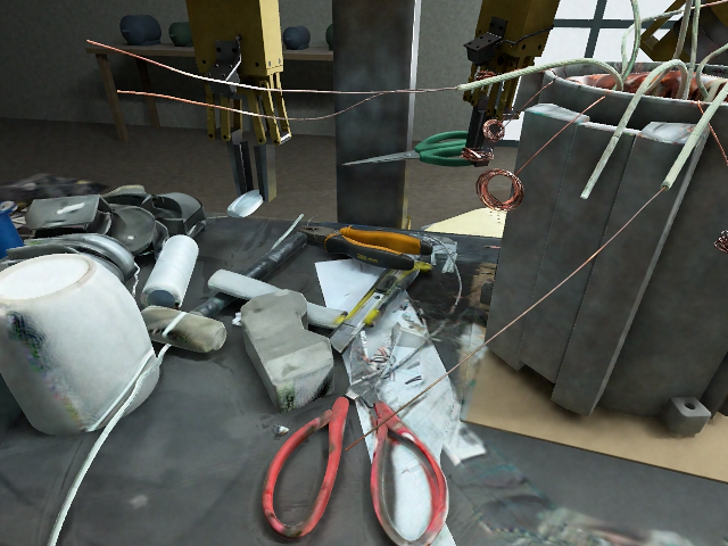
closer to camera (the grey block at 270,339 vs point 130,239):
grey block at 270,339
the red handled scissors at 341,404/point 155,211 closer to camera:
red handled scissors at 341,404
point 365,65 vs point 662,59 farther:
point 365,65
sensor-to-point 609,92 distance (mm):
264
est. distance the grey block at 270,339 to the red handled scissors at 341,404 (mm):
83
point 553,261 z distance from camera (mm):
306
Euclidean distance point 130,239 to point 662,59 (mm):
635
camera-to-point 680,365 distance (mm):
312
